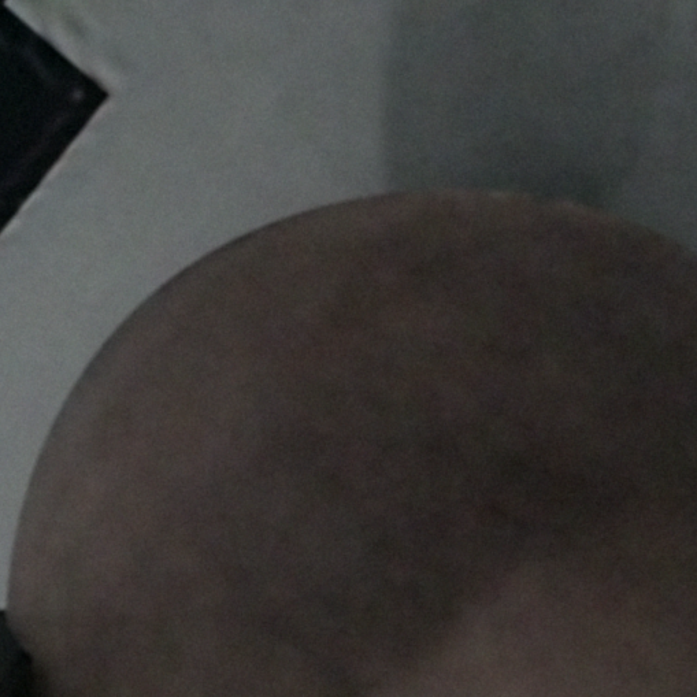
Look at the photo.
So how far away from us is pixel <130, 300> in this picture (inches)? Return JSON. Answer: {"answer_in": 8.6}
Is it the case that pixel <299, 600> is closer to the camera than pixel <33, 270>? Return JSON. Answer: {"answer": true}
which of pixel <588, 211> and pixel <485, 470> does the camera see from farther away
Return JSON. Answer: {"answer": "pixel <588, 211>"}
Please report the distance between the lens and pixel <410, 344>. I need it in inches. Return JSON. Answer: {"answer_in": 5.0}
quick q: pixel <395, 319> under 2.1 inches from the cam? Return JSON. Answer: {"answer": false}
